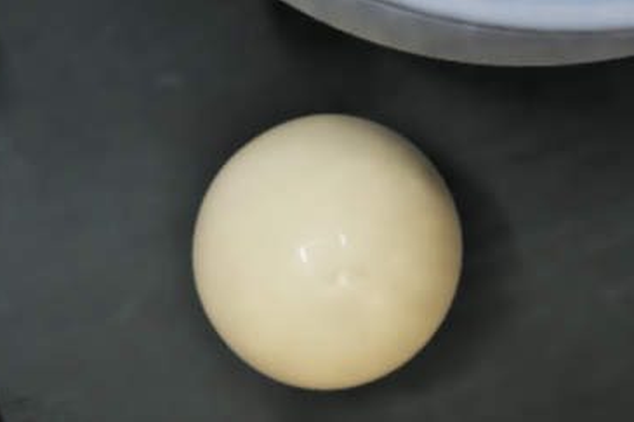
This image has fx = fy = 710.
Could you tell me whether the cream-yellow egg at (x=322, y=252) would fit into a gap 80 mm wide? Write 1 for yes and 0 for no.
1

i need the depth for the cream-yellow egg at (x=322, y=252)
about 84 mm

